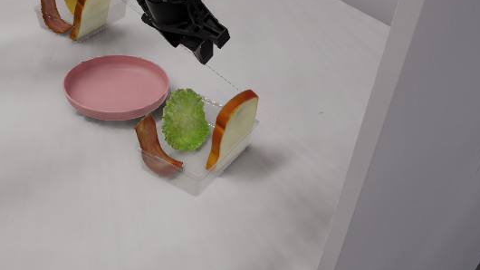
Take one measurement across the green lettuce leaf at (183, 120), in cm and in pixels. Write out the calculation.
True span: about 11.0 cm
Edge pixels: (177, 90), (190, 150)
Apparent span = sqrt((190 - 177)^2 + (150 - 90)^2) = 61 px
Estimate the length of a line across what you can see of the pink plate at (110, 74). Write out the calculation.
True span: about 20.7 cm
Edge pixels: (62, 87), (169, 87)
Apparent span = 169 - 62 = 107 px
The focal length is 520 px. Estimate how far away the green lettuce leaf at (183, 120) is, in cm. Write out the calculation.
Depth = focal length * true span / apparent span = 520 * 11.0 / 61 = 93.8 cm
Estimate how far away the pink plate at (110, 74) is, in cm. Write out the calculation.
Depth = focal length * true span / apparent span = 520 * 20.7 / 107 = 100.6 cm
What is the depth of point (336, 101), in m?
1.131
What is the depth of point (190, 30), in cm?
63.9
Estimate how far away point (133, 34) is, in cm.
126.7
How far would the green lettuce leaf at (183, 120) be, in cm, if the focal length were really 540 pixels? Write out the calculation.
Depth = focal length * true span / apparent span = 540 * 11.0 / 61 = 97.4 cm
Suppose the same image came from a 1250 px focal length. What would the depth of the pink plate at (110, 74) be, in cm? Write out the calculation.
Depth = focal length * true span / apparent span = 1250 * 20.7 / 107 = 241.8 cm
